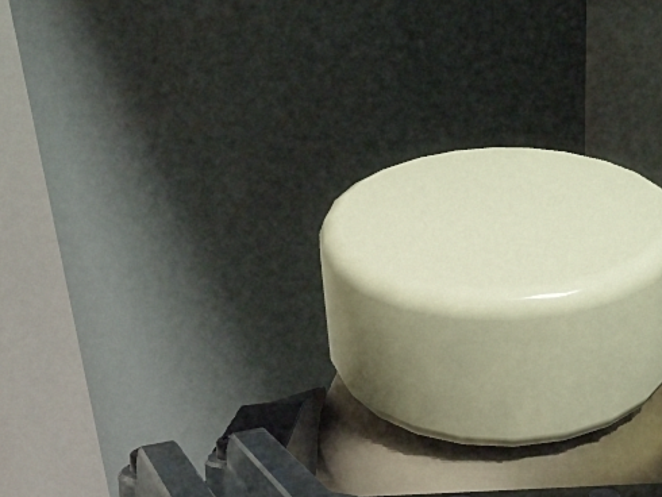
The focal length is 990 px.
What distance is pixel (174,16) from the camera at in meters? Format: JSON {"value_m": 0.358}
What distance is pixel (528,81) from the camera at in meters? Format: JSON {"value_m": 0.639}
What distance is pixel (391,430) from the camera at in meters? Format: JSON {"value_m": 0.192}
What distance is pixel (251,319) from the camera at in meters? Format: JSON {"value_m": 0.429}
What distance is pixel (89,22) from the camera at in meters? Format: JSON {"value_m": 0.327}
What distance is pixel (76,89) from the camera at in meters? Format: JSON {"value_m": 0.328}
